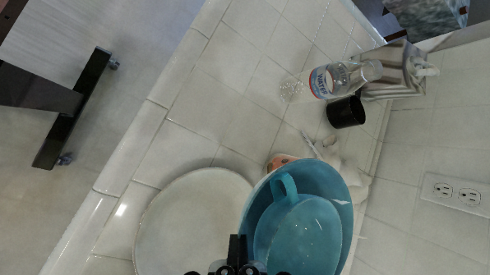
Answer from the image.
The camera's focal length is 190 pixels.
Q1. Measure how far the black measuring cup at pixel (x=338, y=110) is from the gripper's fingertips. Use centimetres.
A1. approx. 39 centimetres

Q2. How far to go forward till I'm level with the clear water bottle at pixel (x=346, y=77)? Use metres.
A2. approx. 0.12 metres

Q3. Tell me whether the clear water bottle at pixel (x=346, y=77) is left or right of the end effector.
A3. right

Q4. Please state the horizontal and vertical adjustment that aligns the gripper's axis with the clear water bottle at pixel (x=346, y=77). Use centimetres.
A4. right 16 centimetres and up 18 centimetres

